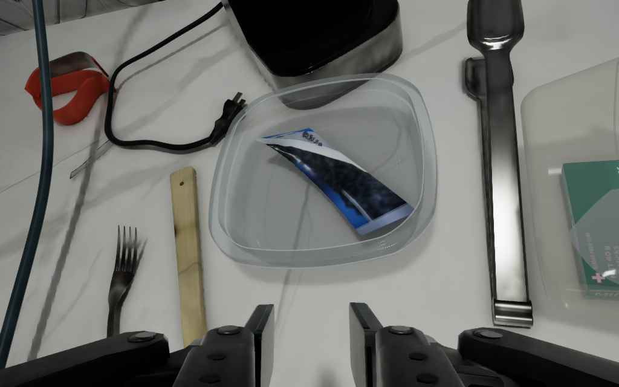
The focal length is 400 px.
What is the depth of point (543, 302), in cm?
24.7
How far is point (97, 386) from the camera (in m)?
0.08
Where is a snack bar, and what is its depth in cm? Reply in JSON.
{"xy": [366, 190], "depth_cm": 30.7}
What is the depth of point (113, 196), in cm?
41.3
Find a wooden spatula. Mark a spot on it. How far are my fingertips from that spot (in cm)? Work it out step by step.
Where the fingertips would meet: pixel (312, 334), depth: about 13.8 cm
Wooden spatula: pixel (194, 318), depth: about 29.9 cm
Forward = object depth - fingertip depth = 29.9 - 13.8 = 16.1 cm
Right of the fingertips: about -8.7 cm
Down from the fingertips: about 4.4 cm
Distance = sqrt(forward^2 + right^2 + down^2) = sqrt(16.1^2 + (-8.7)^2 + 4.4^2) = 18.8 cm
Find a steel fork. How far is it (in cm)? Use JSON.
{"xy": [120, 278], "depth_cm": 34.7}
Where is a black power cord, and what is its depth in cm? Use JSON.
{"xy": [216, 133], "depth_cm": 40.4}
